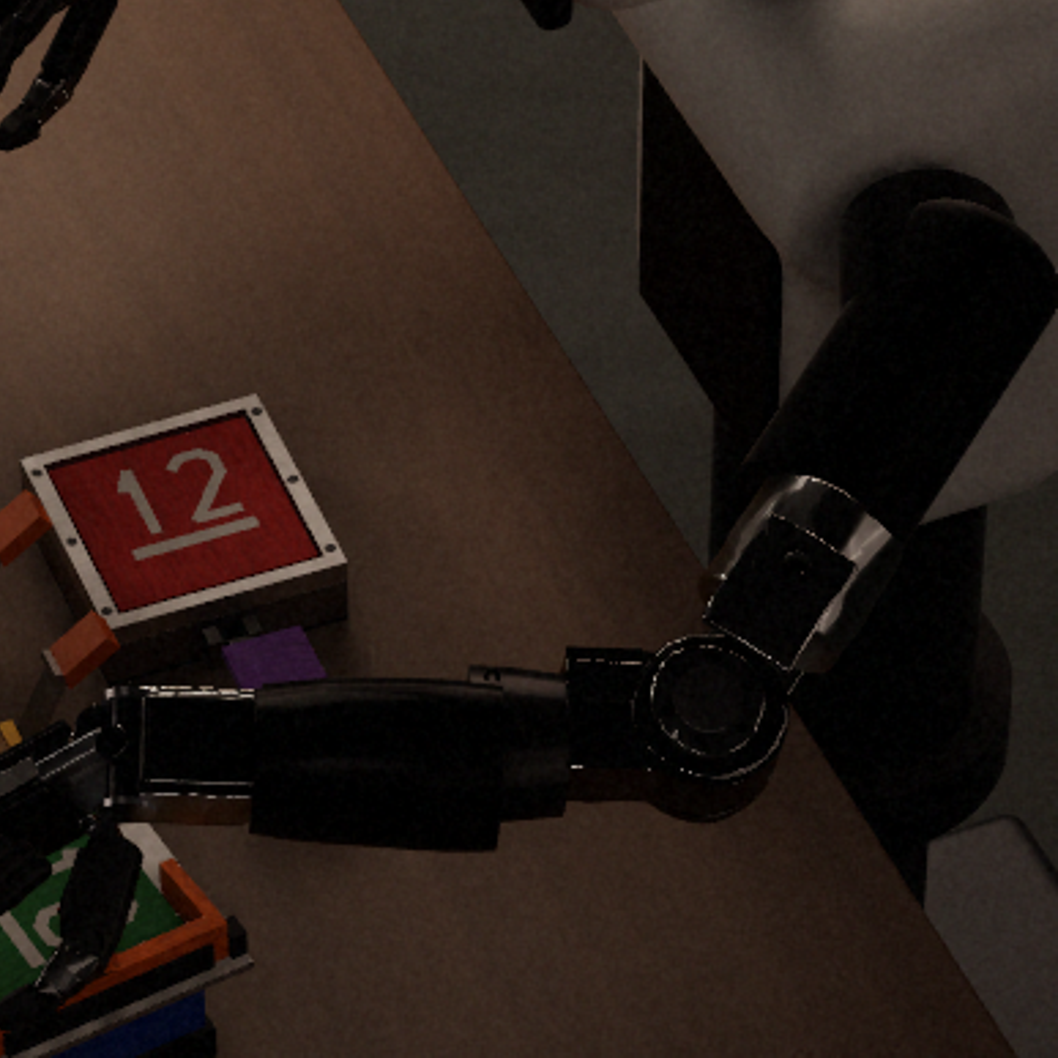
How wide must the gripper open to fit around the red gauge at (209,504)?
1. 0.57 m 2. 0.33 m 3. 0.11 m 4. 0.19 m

3.

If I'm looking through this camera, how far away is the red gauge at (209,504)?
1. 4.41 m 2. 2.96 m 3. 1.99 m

1.

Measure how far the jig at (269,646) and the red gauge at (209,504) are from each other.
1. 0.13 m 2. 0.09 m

1.

